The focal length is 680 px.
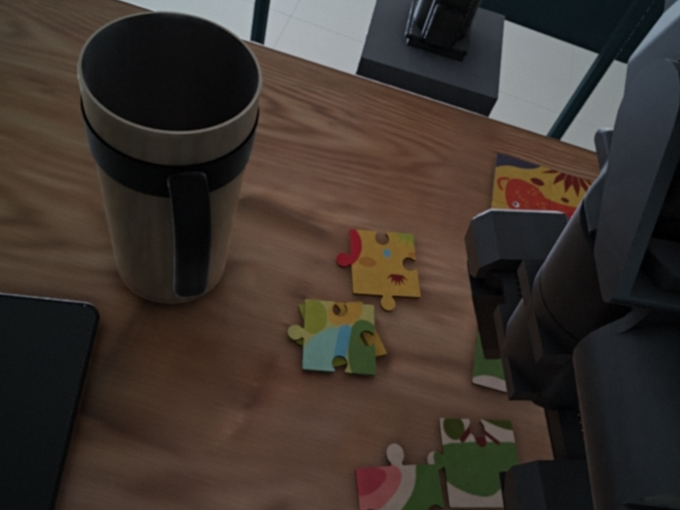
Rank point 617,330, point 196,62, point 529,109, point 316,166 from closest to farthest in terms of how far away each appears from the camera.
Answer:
point 617,330 → point 196,62 → point 316,166 → point 529,109

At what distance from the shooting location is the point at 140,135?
0.31 metres

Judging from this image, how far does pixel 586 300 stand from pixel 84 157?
1.294ft

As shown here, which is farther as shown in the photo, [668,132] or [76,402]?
[76,402]

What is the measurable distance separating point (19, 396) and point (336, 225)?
0.25m

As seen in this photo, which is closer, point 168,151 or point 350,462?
point 168,151

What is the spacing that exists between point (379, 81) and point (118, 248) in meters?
0.35

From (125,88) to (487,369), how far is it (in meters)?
0.30

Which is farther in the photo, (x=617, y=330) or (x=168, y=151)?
(x=168, y=151)

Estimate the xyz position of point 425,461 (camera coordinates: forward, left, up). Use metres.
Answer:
(0.434, -0.055, -0.133)

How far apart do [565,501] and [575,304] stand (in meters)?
0.09

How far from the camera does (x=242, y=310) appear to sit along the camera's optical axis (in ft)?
1.53

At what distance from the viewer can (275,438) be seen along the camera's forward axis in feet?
1.39

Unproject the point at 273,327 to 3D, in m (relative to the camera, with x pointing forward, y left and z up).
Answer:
(0.466, 0.045, -0.050)

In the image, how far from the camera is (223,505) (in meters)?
0.39

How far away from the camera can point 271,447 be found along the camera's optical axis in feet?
1.37

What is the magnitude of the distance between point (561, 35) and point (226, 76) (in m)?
0.69

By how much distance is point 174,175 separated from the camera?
0.33 m

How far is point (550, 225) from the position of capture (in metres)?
0.38

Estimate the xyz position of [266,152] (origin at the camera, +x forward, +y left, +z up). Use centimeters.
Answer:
(55.4, 6.0, 8.4)

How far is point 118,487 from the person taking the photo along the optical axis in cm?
38.9

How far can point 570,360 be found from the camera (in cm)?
28.8

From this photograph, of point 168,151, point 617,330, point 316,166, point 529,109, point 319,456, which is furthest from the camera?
point 529,109
